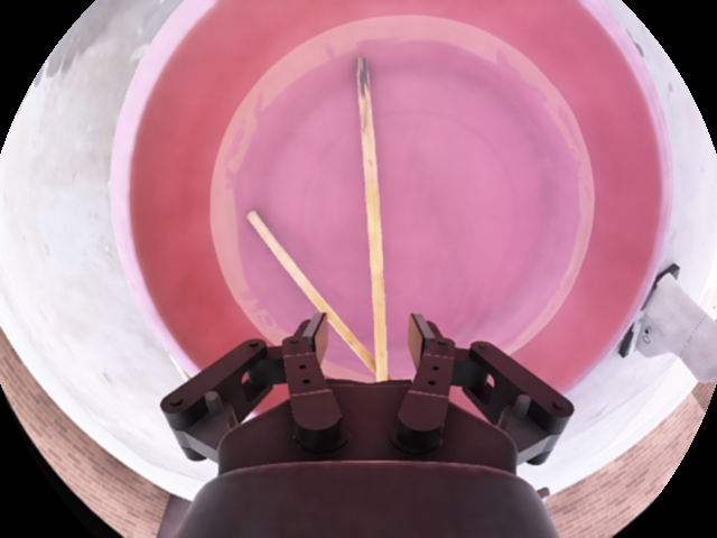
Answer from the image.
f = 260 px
The point at <128, 237> and the long pale stick at pixel <323, 305> sit about 0.18 meters from each other.
The bamboo stick at pixel <374, 231> sits 0.20 meters from the camera.
Going straight from the point at <214, 268> to the bamboo stick at pixel <374, 231> covers 0.16 meters.
Of the point at <214, 268> and the point at <128, 237>, the one in front from the camera's view is the point at <128, 237>.
The range from the camera to the long pale stick at pixel <323, 305> is 0.24 meters.
